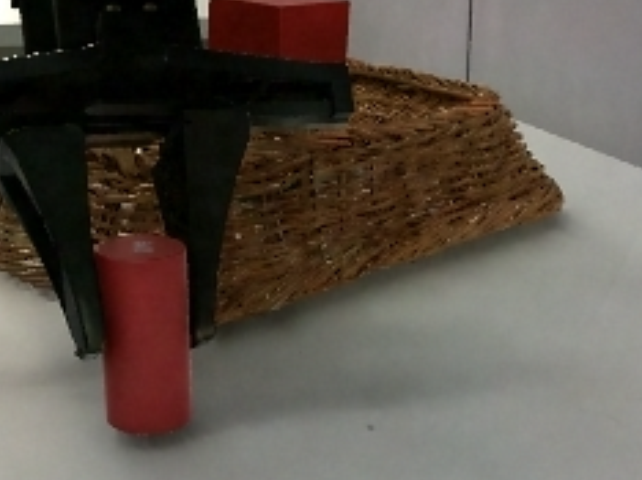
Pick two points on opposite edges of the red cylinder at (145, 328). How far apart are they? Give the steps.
Actual size ~ 6.4 cm
Endpoints: (140, 236), (151, 433)
Size in the image = sqrt((151 - 140)**2 + (433 - 236)**2) = 197 px
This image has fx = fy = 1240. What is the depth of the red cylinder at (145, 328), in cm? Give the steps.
Distance from the camera = focal length * actual size / size in the image = 1240 * 6.4 / 197 = 40.3 cm
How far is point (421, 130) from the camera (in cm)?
61.0
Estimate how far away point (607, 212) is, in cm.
68.6
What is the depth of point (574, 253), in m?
0.612
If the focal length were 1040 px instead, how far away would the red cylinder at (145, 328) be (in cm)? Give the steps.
Distance from the camera = focal length * actual size / size in the image = 1040 * 6.4 / 197 = 33.8 cm
